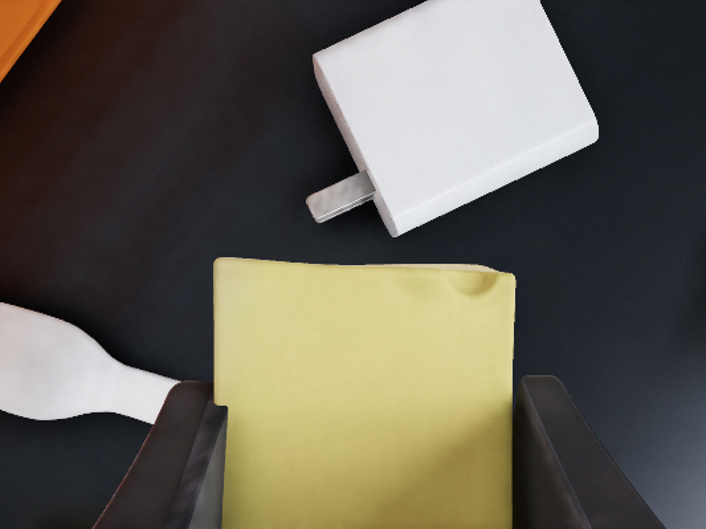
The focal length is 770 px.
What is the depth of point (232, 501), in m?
0.085
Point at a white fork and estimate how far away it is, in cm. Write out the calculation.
Pixel: (39, 358)
Endpoints: (28, 417), (56, 318)
Size in the image = sqrt((56 - 28)^2 + (417 - 318)^2) = 103 px
True size: about 2.5 cm
Depth = focal length * true size / size in the image = 770 * 2.5 / 103 = 18.7 cm
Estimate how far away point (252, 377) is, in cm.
8.5
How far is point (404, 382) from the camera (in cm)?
8.5
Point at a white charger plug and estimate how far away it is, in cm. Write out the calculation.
Pixel: (443, 139)
Endpoints: (385, 20), (470, 201)
Size in the image = sqrt((470 - 385)^2 + (201 - 20)^2) = 200 px
True size: about 4.4 cm
Depth = focal length * true size / size in the image = 770 * 4.4 / 200 = 16.9 cm
